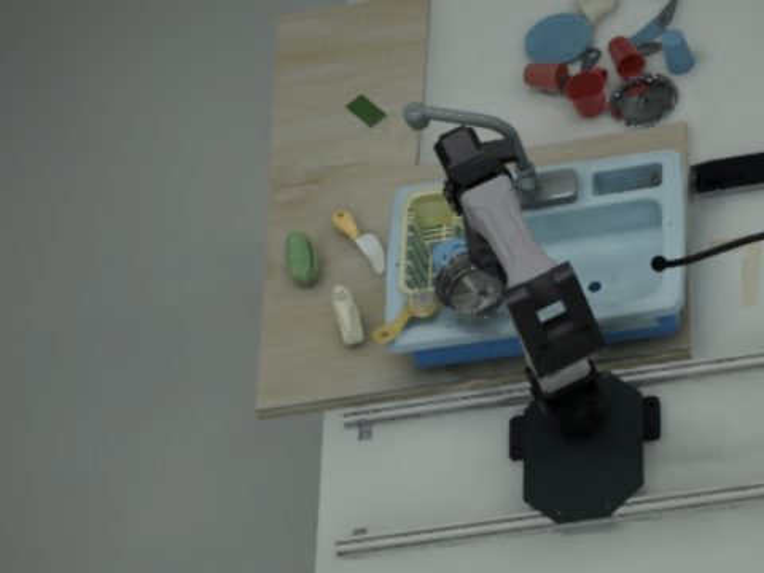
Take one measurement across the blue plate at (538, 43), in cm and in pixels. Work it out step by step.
Physical size ≈ 9.8 cm
Opposite edges: (525, 38), (591, 38)
Size in the image = 591 − 525 = 66 px
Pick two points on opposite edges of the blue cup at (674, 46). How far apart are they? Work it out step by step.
Physical size ≈ 6.4 cm
Opposite edges: (669, 30), (683, 73)
Size in the image = √((683 − 669)² + (73 − 30)²) = 45 px
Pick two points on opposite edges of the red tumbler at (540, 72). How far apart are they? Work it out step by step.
Physical size ≈ 6.0 cm
Opposite edges: (523, 68), (565, 79)
Size in the image = √((565 − 523)² + (79 − 68)²) = 43 px
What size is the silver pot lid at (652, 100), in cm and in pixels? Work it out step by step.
Physical size ≈ 9.7 cm
Opposite edges: (610, 100), (677, 100)
Size in the image = 677 − 610 = 67 px
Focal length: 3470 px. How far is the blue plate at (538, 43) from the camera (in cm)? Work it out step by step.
Distance = focal length × physical size / size in the image = 3470 × 9.8 / 66 = 515.2 cm
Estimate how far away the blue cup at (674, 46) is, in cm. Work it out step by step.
Distance = focal length × physical size / size in the image = 3470 × 6.4 / 45 = 493.5 cm
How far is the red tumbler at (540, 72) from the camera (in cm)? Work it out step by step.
Distance = focal length × physical size / size in the image = 3470 × 6.0 / 43 = 484.2 cm
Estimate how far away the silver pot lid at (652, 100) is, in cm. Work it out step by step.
Distance = focal length × physical size / size in the image = 3470 × 9.7 / 67 = 502.4 cm
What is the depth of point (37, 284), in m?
5.933
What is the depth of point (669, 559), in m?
4.314
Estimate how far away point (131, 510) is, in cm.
556.0
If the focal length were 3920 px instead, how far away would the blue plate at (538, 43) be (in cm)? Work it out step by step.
Distance = focal length × physical size / size in the image = 3920 × 9.8 / 66 = 582.1 cm
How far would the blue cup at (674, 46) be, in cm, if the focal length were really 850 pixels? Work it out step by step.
Distance = focal length × physical size / size in the image = 850 × 6.4 / 45 = 120.9 cm
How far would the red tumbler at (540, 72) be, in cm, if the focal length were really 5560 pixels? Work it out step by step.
Distance = focal length × physical size / size in the image = 5560 × 6.0 / 43 = 775.8 cm
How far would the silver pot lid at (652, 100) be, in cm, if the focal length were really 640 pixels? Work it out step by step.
Distance = focal length × physical size / size in the image = 640 × 9.7 / 67 = 92.7 cm
